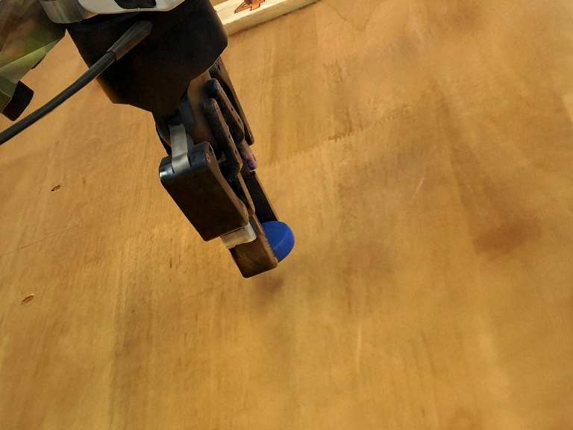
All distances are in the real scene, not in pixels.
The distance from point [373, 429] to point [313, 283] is 155 mm.
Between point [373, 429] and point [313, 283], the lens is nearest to point [373, 429].
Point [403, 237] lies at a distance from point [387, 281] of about 41 mm.
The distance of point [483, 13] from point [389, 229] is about 268 mm.
